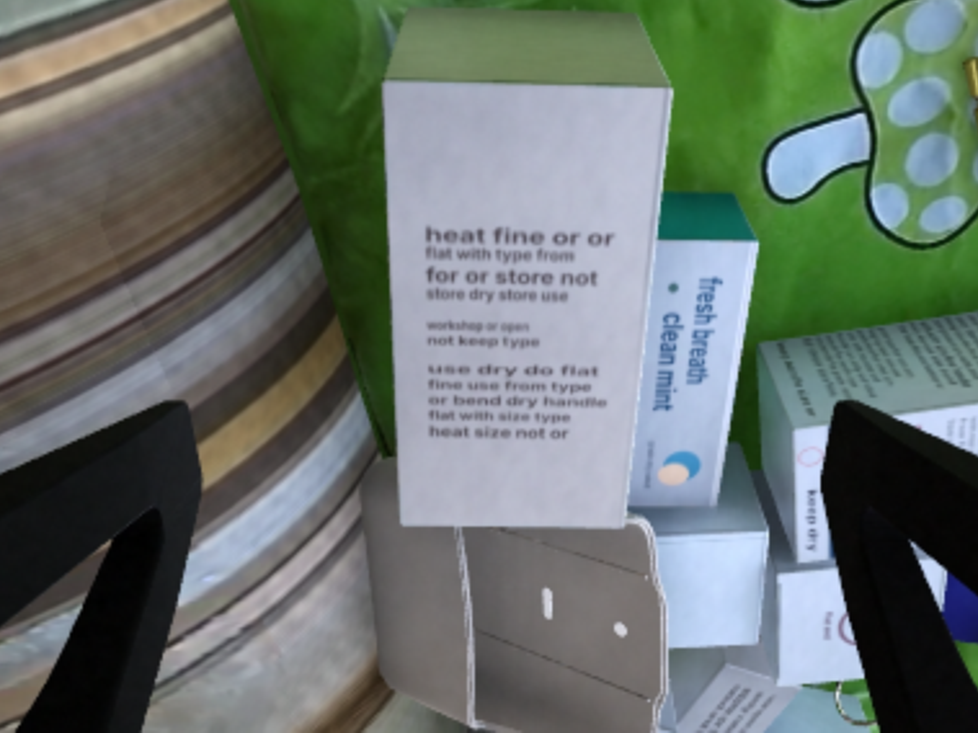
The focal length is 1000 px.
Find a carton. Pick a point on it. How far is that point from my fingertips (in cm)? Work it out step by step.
Where the fingertips would meet: pixel (511, 442), depth ≈ 13.1 cm
Carton: pixel (483, 120), depth ≈ 16.7 cm
Forward = object depth - fingertip depth = 16.7 - 13.1 = 3.6 cm
Right of the fingertips ≈ -0.5 cm
Down from the fingertips ≈ -4.9 cm
Distance = √(forward² + right² + down²) = √(3.6² + (-0.5)² + (-4.9)²) = 6.1 cm
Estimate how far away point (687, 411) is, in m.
0.228
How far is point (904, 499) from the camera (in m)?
0.106
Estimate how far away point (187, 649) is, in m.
0.223
